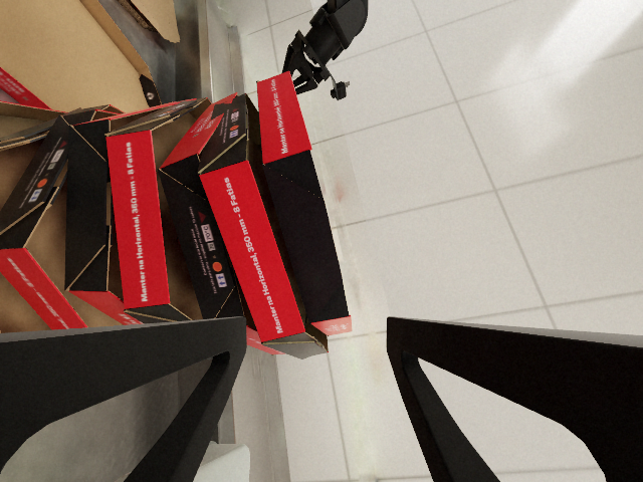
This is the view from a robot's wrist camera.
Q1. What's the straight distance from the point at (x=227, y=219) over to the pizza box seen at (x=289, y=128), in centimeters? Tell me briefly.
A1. My estimate is 9.2 centimeters.

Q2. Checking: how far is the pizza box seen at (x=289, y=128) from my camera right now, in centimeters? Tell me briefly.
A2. Around 16.6 centimeters.

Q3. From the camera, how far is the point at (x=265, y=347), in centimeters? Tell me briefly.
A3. 25.3 centimeters from the camera.

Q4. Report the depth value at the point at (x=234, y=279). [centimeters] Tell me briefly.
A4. It's about 17.1 centimeters away.

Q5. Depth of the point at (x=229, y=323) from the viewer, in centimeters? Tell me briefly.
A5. I'd estimate 6.5 centimeters.

